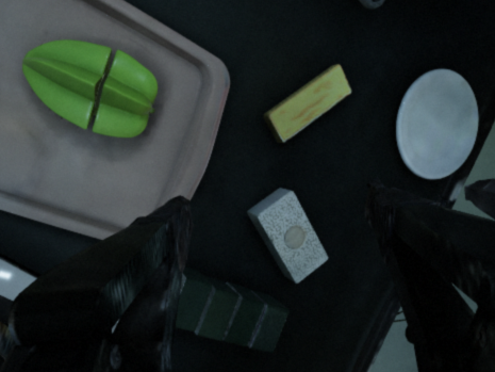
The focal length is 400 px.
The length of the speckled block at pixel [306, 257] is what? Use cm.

7.4 centimetres

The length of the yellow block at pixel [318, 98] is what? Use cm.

7.7 centimetres

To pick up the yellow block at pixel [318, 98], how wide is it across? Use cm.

2.7 centimetres

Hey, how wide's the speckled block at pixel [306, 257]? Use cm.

4.1 centimetres

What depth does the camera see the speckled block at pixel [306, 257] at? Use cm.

33.1 centimetres

